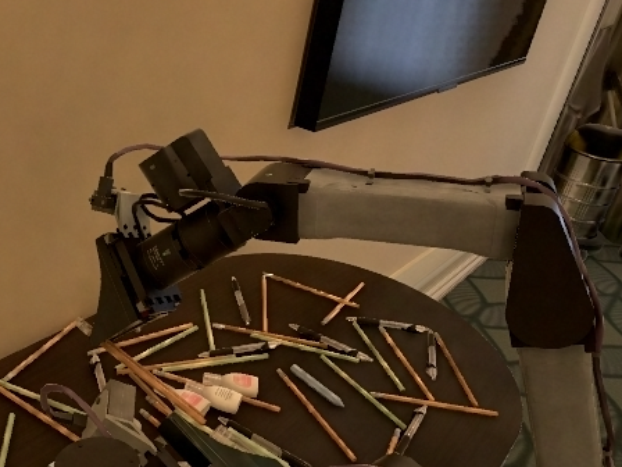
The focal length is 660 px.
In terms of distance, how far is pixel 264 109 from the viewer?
4.034 ft

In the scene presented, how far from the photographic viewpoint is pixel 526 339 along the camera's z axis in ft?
1.92

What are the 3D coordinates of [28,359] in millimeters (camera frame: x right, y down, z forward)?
(-395, 176, 862)

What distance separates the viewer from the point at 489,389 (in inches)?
42.75

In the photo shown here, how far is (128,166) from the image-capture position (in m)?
0.96

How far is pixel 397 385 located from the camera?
1028 millimetres

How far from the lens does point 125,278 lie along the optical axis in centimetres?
66.9

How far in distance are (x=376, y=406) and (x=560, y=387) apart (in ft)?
1.30

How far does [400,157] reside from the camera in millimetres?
1932

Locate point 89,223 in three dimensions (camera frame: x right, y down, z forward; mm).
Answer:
(-328, -16, 933)

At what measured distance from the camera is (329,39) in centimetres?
123.9

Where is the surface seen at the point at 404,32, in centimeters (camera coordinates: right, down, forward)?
(18.6, -42.7, 149.8)

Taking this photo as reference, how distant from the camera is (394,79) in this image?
155.4 cm

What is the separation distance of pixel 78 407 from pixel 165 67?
1.641ft

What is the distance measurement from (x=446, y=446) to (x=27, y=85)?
2.373 feet

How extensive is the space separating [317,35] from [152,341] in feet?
2.10
